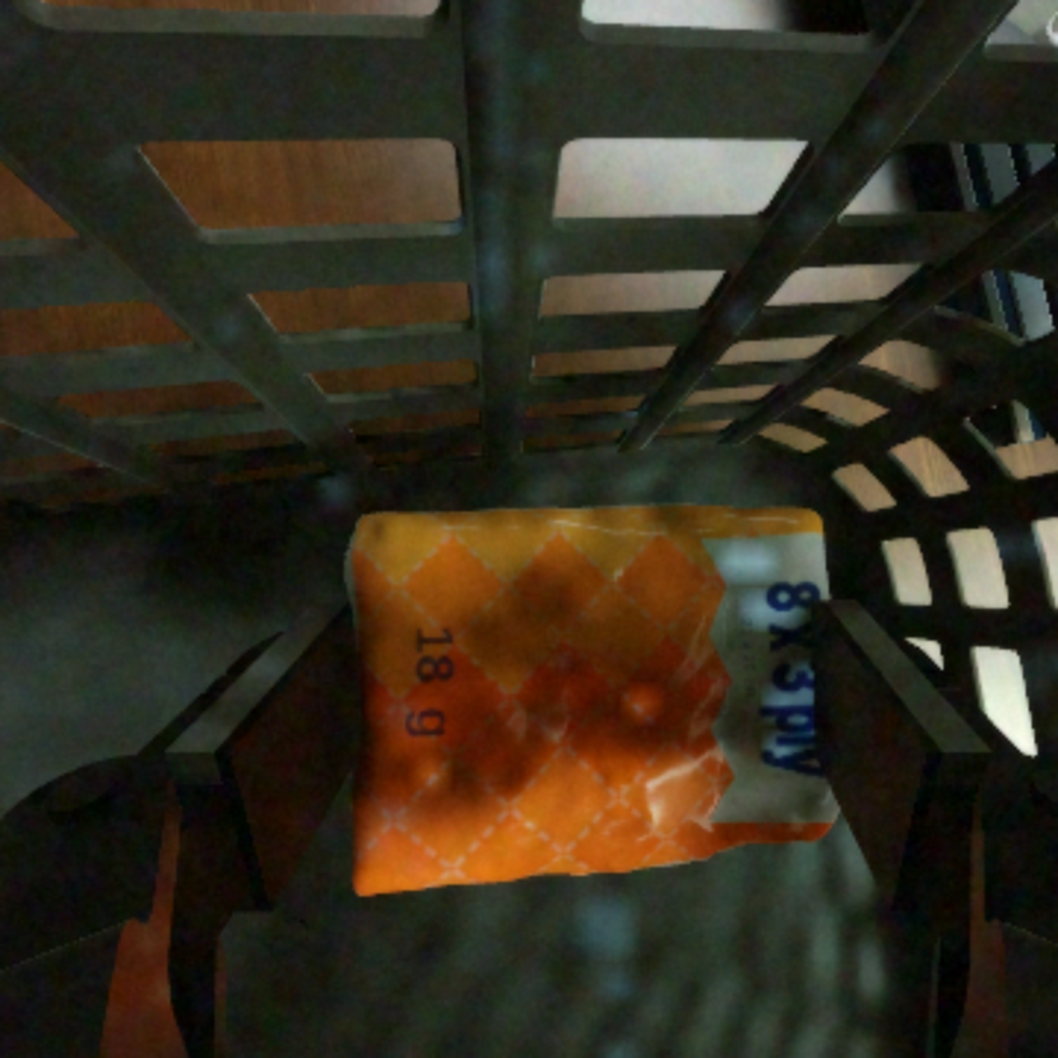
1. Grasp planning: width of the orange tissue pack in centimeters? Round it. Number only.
7
